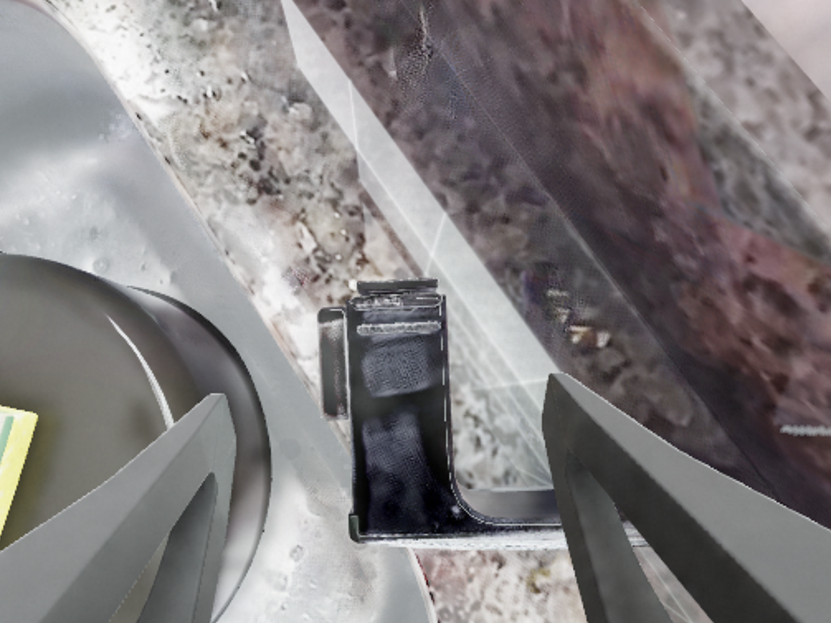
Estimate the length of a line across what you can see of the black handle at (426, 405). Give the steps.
Real span ≈ 7.2 cm
Edge pixels: (397, 279), (460, 550)
Span in pixels = √((460 - 397)² + (550 - 279)²) = 278 px
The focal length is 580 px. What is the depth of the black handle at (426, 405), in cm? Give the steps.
Depth = focal length × real span / span in pixels = 580 × 7.2 / 278 = 15.0 cm
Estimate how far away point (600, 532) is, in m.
0.10
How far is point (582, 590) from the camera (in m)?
0.10
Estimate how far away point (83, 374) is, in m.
0.24
